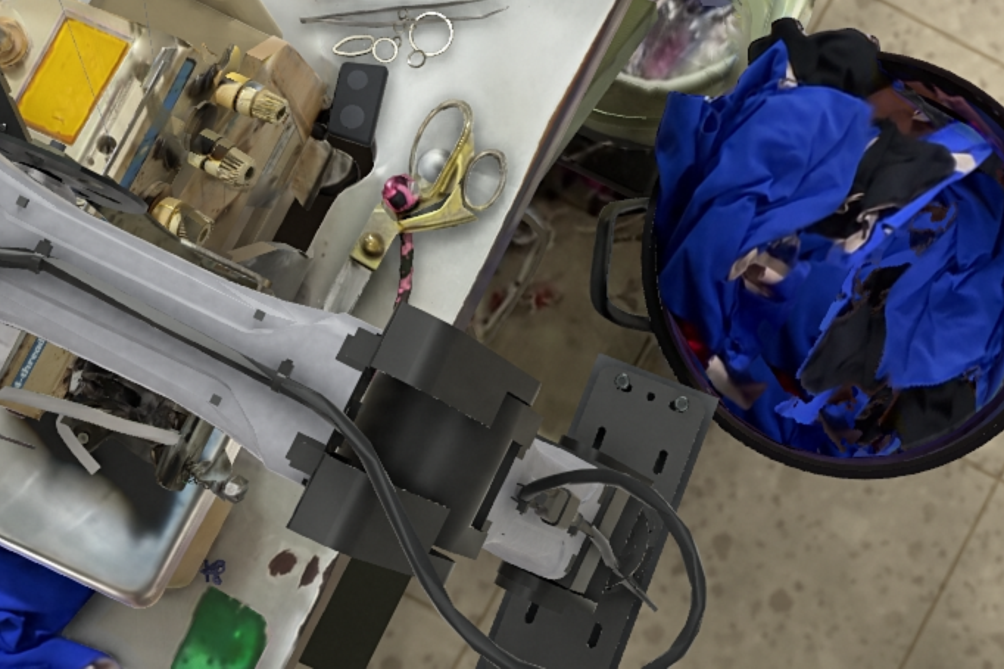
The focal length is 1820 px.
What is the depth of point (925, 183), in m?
1.543
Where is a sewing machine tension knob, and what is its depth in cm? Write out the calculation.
Location: (253, 93)
Opposite edges: (217, 82), (284, 116)
Apparent span = sqrt((284 - 217)^2 + (116 - 82)^2) = 75 px
True span ≈ 3.8 cm
Depth = focal length * true span / apparent span = 1820 * 3.8 / 75 = 92.2 cm
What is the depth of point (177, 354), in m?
0.647
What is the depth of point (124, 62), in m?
0.926
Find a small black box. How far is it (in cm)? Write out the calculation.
Location: (352, 80)
Opposite edges: (348, 141), (365, 63)
Apparent span = sqrt((365 - 348)^2 + (141 - 63)^2) = 80 px
True span ≈ 5.1 cm
Depth = focal length * true span / apparent span = 1820 * 5.1 / 80 = 116.0 cm
